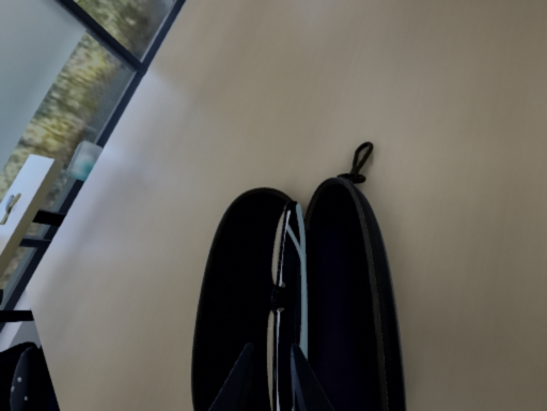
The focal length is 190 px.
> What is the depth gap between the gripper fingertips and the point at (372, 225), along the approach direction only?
1.4 cm
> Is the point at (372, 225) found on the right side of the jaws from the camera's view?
Yep
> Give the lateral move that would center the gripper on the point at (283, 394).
Right by 0.7 cm
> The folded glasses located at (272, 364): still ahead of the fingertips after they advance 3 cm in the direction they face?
Nope
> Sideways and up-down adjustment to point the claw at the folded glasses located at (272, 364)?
Right by 0.0 cm, down by 2.7 cm
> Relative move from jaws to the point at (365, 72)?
Right by 9.4 cm, up by 18.2 cm, forward by 13.8 cm
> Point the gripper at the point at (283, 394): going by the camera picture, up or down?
Down
